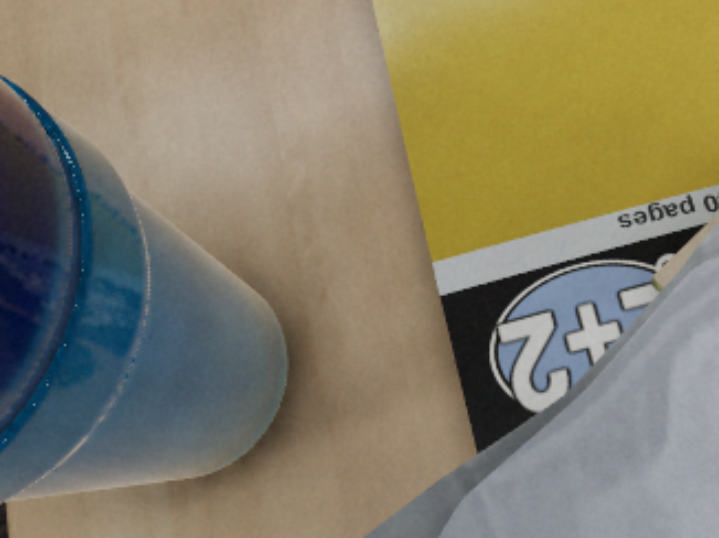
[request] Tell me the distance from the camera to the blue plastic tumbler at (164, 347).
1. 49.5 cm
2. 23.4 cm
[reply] 2
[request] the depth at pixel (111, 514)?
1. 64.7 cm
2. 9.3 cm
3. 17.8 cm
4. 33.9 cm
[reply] 4
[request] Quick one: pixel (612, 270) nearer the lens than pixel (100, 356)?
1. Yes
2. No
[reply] 2
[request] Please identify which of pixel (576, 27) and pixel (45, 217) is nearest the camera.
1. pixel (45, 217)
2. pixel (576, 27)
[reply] 1
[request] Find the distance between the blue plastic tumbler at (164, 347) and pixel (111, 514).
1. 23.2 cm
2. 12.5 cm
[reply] 2
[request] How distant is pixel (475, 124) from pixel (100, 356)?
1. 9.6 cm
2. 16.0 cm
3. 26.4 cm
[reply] 2
